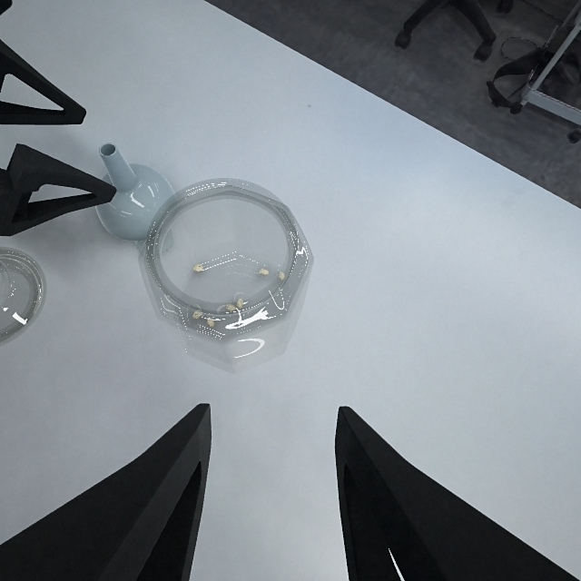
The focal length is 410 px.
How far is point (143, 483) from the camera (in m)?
0.066
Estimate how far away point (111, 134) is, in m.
0.452
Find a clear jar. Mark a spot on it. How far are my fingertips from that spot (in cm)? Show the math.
Where the fingertips would meet: at (274, 423), depth ≈ 11.2 cm
Clear jar: at (211, 213), depth ≈ 32.5 cm
Forward = object depth − fingertip depth = 32.5 − 11.2 = 21.3 cm
Right of the fingertips ≈ -5.9 cm
Down from the fingertips ≈ -9.7 cm
Distance = √(forward² + right² + down²) = √(21.3² + (-5.9)² + (-9.7)²) = 24.1 cm
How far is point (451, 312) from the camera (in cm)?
39.7
